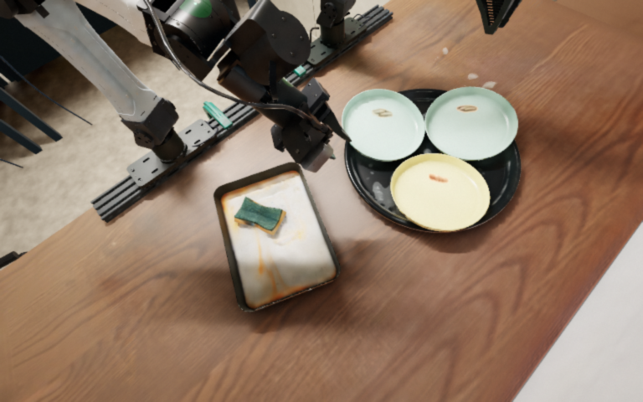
[request] depth of the rectangular tray located at (300, 257)
Use a full sentence.
[reply] Along the camera's viewing axis, the rectangular tray located at (300, 257) is 59.1 centimetres out.
[request] Judging from the image, how far is the yellow plate located at (451, 198) from the mint green plate located at (380, 136)? Use a full sentence.
[reply] The real-world distance between the yellow plate located at (451, 198) and the mint green plate located at (380, 136) is approximately 20.3 centimetres.
[request] Depth of the spot at (525, 178) from the viewer? Use a full sentence.
[reply] From where the picture was taken, the spot at (525, 178) is about 64.7 centimetres away.
[request] Ranking the spot at (187, 391) and the yellow plate located at (451, 198) by distance from the camera, which comes out farther? Use a full sentence.
[reply] Between the spot at (187, 391) and the yellow plate located at (451, 198), the more distant from the lens is the yellow plate located at (451, 198).
[request] how far between the rectangular tray located at (300, 257) and the spot at (187, 391)
Use a full sentence.
[reply] The actual distance between the rectangular tray located at (300, 257) and the spot at (187, 391) is close to 28.5 centimetres.
[request] At what distance from the camera does the mint green plate located at (380, 136) appear? Use a full sentence.
[reply] The distance between the lens and the mint green plate located at (380, 136) is 70.1 centimetres.
[request] Need depth of the spot at (126, 18) from the camera. Use a full sentence.
[reply] Relative to the camera, the spot at (126, 18) sits at a depth of 34.3 centimetres.
